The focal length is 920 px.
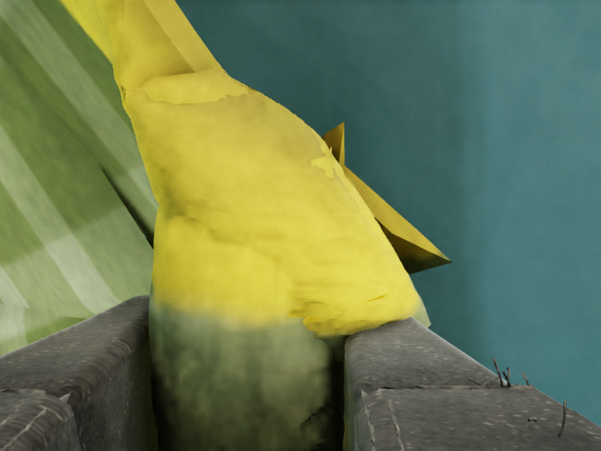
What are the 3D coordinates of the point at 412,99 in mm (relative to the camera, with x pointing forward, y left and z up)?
(182, -22, 25)

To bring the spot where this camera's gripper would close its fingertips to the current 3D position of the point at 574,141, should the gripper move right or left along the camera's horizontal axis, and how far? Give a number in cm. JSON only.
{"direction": "right", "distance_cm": 5.2}

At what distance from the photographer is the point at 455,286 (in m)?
0.169

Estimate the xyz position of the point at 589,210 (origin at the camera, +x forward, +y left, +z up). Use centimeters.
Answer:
(15.9, -5.1, 0.3)

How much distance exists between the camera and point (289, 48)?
0.201m

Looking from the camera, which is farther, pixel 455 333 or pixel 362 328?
pixel 455 333

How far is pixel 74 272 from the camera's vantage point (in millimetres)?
156

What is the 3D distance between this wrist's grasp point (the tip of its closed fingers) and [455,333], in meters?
0.099

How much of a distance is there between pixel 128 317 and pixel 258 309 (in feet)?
0.041

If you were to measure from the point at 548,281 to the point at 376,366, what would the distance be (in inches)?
4.58

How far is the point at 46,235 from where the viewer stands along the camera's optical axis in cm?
15.5

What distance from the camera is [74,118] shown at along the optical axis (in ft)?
0.416

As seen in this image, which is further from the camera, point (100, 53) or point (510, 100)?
point (510, 100)

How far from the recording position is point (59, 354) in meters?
0.055

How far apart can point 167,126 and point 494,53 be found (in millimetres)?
123

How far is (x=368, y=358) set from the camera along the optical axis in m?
0.053

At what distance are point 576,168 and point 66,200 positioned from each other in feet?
0.286

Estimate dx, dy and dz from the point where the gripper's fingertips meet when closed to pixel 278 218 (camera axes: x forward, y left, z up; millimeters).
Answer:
(-17, -2, 7)

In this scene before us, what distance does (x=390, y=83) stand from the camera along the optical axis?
18.5 cm

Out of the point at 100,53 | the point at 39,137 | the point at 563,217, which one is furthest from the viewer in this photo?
the point at 563,217

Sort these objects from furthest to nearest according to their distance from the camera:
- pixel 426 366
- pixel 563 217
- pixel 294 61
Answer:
pixel 294 61
pixel 563 217
pixel 426 366

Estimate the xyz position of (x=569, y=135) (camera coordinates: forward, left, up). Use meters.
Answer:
(0.163, -0.048, 0.016)

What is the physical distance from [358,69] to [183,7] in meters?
0.053

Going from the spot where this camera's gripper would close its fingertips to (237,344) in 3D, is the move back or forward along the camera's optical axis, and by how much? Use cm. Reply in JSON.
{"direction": "back", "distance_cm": 1.9}

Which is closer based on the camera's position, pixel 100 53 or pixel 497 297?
pixel 100 53

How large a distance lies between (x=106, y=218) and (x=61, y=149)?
0.039 feet

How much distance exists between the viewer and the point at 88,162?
0.133m
